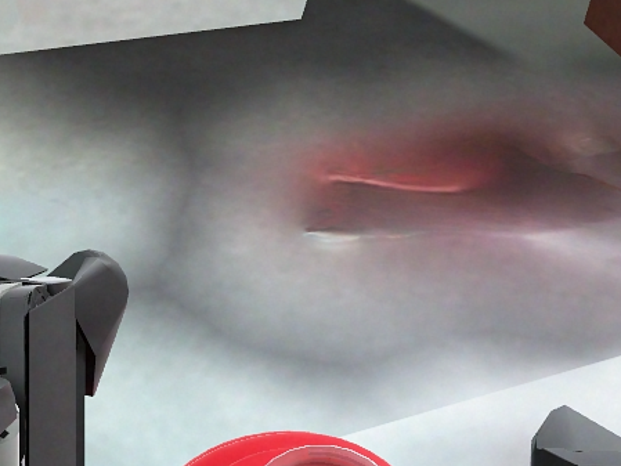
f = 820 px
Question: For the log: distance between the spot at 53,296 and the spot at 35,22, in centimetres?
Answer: 42.3 centimetres

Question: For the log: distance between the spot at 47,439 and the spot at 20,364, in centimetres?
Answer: 1.5 centimetres

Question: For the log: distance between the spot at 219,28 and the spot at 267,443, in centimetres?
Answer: 38.3 centimetres

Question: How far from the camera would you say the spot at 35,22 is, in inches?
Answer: 18.6 inches

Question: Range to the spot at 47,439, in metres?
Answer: 0.089 metres

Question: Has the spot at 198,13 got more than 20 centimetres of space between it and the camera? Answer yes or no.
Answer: yes

